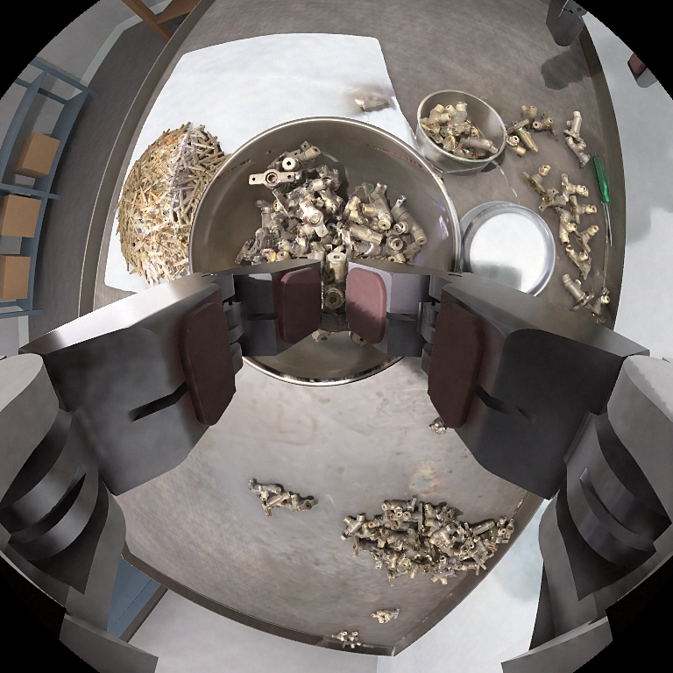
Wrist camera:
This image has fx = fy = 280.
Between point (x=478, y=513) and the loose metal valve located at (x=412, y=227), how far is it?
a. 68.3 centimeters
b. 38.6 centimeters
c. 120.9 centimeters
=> b
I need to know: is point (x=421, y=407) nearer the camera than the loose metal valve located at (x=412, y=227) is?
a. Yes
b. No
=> b
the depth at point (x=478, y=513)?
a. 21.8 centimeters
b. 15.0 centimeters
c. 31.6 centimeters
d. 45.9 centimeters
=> c
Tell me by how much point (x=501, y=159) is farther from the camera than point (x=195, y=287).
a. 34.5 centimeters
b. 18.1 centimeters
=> b
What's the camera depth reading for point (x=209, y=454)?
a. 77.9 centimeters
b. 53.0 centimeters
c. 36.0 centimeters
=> c
